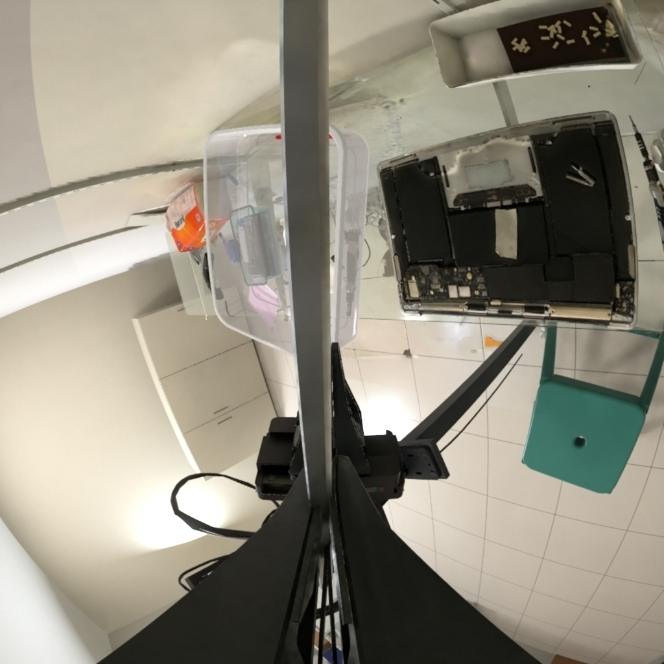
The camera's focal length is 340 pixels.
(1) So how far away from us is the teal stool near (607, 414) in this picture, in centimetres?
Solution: ~60.5 cm
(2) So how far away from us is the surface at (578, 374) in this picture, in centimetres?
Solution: ~102.5 cm
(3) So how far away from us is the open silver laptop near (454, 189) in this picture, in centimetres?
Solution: ~34.5 cm
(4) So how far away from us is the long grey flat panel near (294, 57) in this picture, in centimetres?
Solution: ~2.4 cm
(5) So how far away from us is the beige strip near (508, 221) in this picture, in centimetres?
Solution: ~30.8 cm
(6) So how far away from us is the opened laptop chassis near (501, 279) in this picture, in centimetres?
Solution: ~33.6 cm
